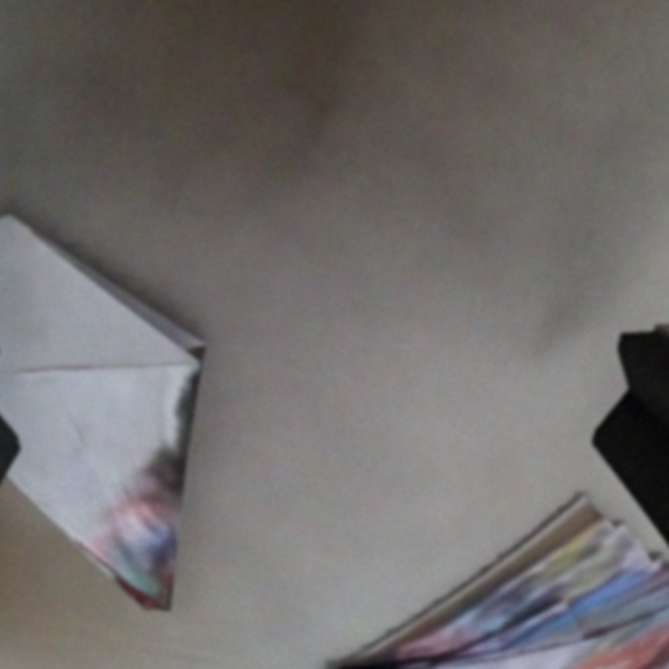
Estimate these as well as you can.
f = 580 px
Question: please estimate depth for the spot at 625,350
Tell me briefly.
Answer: It's roughly 8.0 cm from the lens.

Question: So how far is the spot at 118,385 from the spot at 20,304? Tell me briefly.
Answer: Close to 2.3 cm.

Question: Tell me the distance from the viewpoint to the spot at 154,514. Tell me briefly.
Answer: 10.9 cm or so.

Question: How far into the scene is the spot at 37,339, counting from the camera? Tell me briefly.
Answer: I'd say 9.3 cm.

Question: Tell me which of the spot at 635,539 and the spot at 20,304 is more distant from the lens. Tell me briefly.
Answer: The spot at 635,539 is the farther one.

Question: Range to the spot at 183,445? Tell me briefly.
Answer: It's about 10.0 cm away.

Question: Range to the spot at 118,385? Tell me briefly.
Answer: The camera is 9.6 cm from the spot at 118,385.

